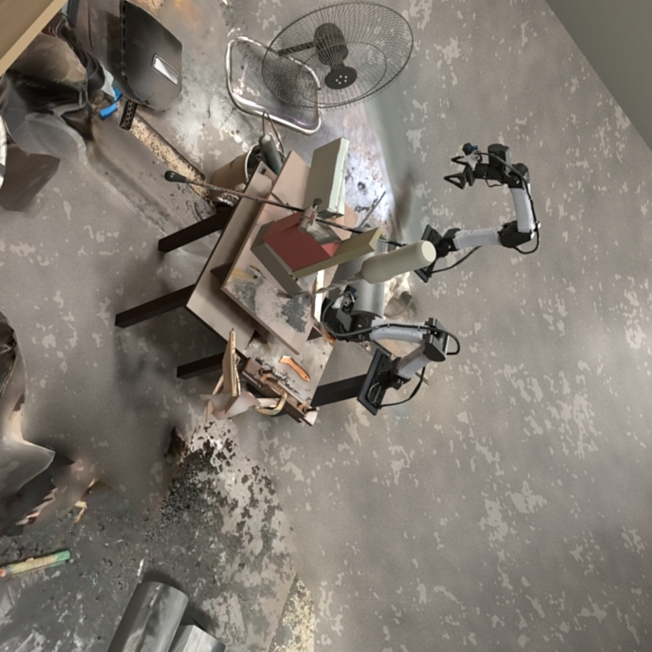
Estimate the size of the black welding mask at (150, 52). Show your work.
Real span ≈ 35.1 cm
Opposite edges: (150, 13), (152, 107)
Span in pixels = √((152 - 150)² + (107 - 13)²) = 94 px
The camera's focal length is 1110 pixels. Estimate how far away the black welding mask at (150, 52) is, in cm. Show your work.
Depth = focal length · real span / span in pixels = 1110 · 35.1 / 94 = 414.5 cm
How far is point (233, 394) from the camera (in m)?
3.250
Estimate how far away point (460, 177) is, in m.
3.832
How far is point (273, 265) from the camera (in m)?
3.343
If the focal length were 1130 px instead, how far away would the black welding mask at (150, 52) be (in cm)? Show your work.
Depth = focal length · real span / span in pixels = 1130 · 35.1 / 94 = 421.9 cm
